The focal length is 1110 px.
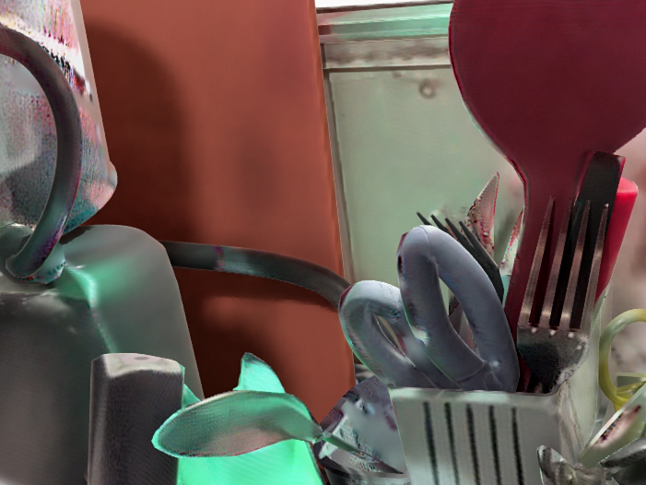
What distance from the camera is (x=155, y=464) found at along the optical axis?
346mm

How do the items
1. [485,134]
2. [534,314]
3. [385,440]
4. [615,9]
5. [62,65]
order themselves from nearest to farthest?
[615,9] → [485,134] → [534,314] → [62,65] → [385,440]

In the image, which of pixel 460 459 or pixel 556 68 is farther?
pixel 460 459

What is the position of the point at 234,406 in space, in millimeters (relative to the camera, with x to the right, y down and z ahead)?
(-29, 53, 363)

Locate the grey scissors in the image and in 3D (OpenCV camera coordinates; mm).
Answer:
(435, 256), at (38, 5, 380)

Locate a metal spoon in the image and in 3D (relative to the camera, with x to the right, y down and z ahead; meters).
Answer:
(222, 414), at (-0.032, 0.055, 0.359)

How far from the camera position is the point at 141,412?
1.122 feet

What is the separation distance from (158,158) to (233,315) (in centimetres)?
9.4

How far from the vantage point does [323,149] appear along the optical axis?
0.54 meters

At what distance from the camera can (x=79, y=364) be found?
1.299 feet

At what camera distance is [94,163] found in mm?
466

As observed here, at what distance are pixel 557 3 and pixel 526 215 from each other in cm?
7.6

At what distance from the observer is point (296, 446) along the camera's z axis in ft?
1.36

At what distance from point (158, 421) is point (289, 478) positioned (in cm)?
7.2

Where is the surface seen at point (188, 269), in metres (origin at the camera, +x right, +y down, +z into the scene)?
(-0.074, 0.015, 0.612)

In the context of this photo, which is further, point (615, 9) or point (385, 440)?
point (385, 440)

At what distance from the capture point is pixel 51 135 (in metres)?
0.43

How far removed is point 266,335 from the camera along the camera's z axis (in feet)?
1.95

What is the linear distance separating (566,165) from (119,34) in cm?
30.1
